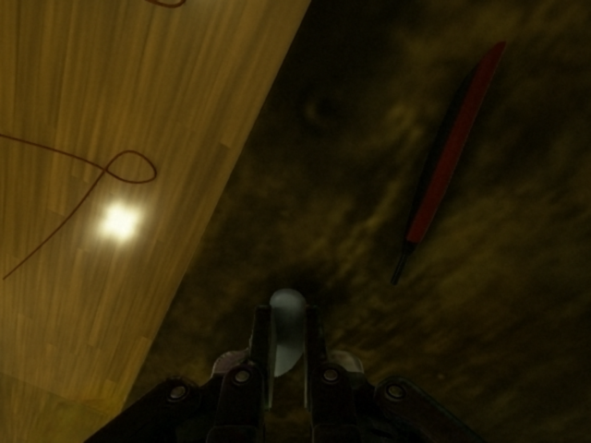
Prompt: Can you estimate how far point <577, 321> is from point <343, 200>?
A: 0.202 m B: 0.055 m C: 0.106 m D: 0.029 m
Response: C

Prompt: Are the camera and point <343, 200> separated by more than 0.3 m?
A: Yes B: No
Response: B

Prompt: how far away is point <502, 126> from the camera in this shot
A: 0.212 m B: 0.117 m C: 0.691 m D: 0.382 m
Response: B

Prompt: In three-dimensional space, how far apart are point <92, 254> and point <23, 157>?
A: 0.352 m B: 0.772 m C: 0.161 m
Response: A

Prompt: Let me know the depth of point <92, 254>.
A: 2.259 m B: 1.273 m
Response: B

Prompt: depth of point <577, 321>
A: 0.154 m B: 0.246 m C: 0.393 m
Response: A

